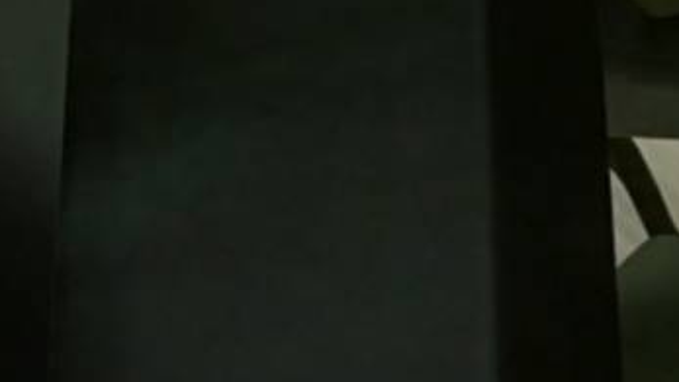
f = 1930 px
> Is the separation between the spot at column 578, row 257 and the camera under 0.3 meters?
Yes.
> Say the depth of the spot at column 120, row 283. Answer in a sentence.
The camera is separated from the spot at column 120, row 283 by 0.170 meters.
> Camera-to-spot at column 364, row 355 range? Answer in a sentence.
The z-distance from the camera to the spot at column 364, row 355 is 0.152 meters.
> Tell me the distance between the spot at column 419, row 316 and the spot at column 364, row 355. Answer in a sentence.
The segment joining the spot at column 419, row 316 and the spot at column 364, row 355 has a length of 0.006 meters.
